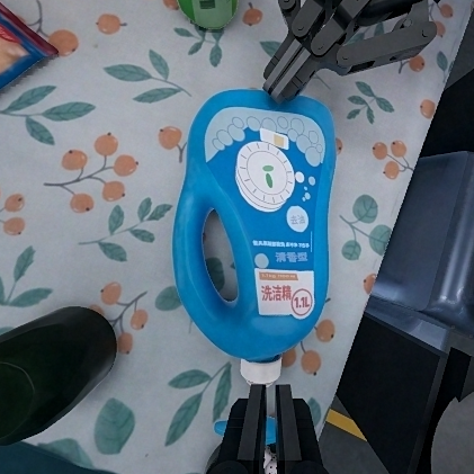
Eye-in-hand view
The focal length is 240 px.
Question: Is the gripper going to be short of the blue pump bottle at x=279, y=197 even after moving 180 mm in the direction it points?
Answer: no

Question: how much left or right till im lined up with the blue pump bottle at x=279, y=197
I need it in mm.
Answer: 6 mm to the right

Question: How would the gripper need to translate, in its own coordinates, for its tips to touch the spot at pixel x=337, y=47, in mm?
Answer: 44 mm to the right, 201 mm up, 54 mm forward

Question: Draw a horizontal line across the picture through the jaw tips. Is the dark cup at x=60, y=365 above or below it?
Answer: above

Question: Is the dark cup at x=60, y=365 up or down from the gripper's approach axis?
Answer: down

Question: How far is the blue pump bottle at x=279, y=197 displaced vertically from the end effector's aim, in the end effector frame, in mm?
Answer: 103 mm up

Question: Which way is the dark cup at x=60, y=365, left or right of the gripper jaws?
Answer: left

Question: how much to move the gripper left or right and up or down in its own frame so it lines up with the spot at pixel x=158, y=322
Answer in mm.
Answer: 108 mm to the left, 11 mm down

